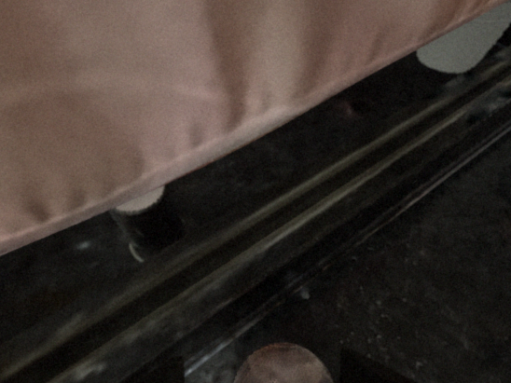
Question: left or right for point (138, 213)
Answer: left

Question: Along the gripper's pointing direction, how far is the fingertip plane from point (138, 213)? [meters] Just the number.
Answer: 0.006

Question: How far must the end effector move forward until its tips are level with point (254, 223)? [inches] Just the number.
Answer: 2.1

